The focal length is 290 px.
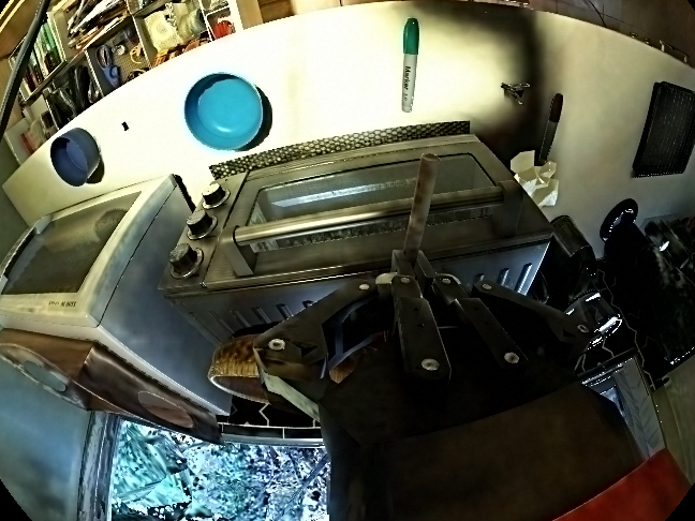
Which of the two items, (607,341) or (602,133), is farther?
(607,341)

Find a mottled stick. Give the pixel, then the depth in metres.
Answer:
(419,220), 0.127 metres

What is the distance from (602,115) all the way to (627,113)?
0.089 m

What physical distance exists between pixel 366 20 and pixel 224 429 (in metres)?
0.816

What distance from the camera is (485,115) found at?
379mm

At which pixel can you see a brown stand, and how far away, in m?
(129, 391), 0.283 m

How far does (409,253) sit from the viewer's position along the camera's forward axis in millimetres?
143

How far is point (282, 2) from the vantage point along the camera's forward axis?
82.4cm

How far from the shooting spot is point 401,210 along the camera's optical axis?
0.217m

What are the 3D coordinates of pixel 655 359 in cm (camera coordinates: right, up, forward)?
(82.1, -28.2, 41.9)

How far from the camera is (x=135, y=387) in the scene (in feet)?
0.985

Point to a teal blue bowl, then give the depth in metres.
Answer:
(227, 110), 0.357 metres

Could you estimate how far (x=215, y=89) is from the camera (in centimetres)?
32.9

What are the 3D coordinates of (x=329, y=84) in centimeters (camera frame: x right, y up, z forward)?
(-2.5, 24.2, 34.6)

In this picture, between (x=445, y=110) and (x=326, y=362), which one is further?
(x=445, y=110)

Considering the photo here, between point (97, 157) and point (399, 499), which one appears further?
point (97, 157)

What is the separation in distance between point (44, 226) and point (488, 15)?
0.913 meters

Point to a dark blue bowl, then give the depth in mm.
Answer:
(77,162), 369 mm

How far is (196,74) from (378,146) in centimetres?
28.9

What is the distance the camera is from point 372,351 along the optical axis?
0.924 feet

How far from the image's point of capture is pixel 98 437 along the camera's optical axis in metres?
0.569
